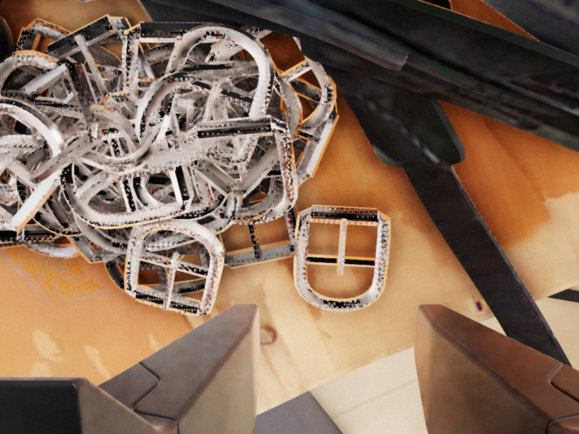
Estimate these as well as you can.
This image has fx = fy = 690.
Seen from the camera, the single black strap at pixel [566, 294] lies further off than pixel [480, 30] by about 448 millimeters.
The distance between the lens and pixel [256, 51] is 119 millimeters.
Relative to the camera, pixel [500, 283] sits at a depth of 135 millimeters.
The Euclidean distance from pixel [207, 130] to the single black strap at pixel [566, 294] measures 499 millimeters.
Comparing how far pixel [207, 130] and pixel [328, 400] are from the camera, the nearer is pixel [207, 130].
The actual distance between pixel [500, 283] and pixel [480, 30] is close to 52 millimeters.
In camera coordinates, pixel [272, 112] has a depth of 128 millimeters.
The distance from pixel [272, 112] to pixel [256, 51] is 13 millimeters.
